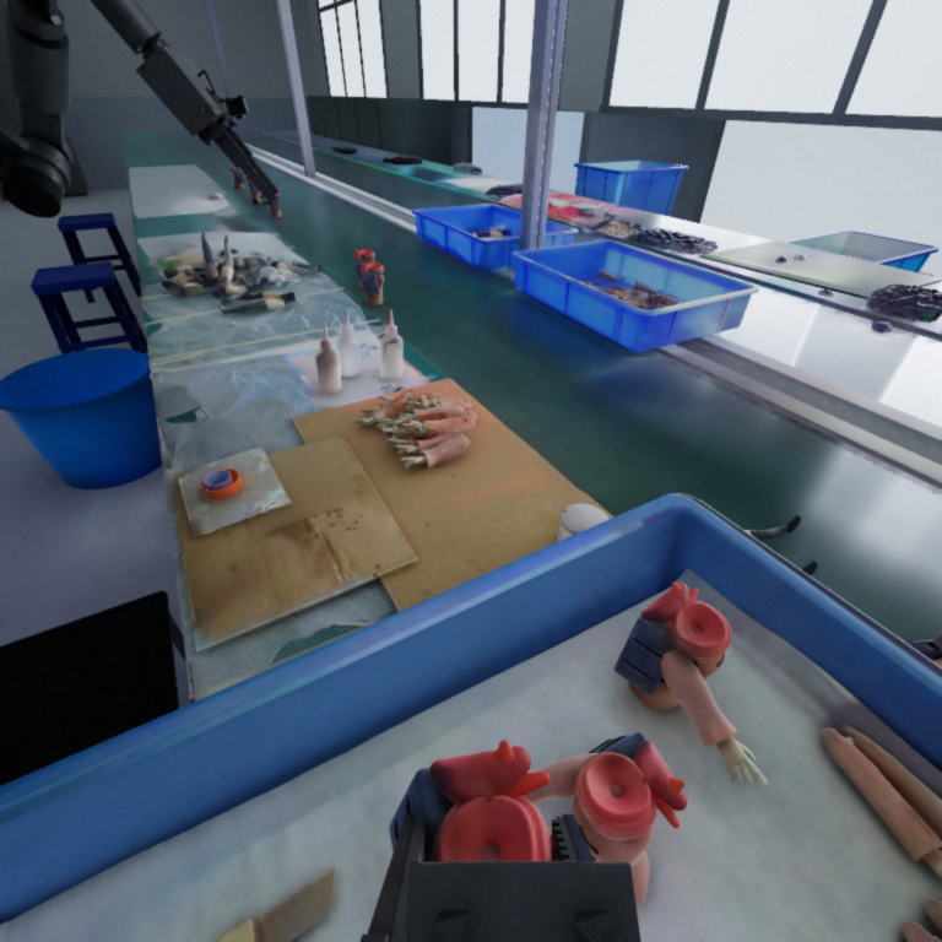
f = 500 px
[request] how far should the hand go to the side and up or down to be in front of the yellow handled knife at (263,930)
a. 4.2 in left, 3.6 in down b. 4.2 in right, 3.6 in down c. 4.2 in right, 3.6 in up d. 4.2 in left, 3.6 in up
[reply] a.
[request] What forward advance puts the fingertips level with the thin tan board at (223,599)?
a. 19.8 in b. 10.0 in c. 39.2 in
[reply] b.
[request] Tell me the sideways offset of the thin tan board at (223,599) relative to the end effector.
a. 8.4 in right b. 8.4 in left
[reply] b.
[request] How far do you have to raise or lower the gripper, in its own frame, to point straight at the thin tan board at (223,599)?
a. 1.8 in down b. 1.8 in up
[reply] b.
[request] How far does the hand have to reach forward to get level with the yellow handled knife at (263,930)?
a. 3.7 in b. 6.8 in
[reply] a.
